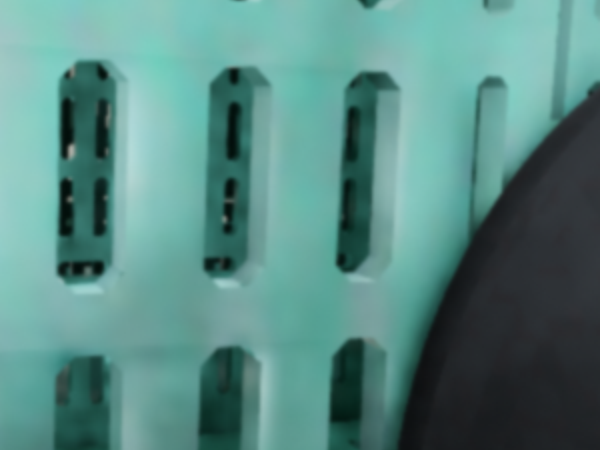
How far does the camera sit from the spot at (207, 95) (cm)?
9.3 centimetres

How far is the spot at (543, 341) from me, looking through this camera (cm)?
10.4 centimetres

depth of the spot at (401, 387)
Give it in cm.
11.1 centimetres

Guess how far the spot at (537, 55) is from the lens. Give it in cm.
11.3 centimetres

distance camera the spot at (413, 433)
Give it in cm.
10.6 centimetres

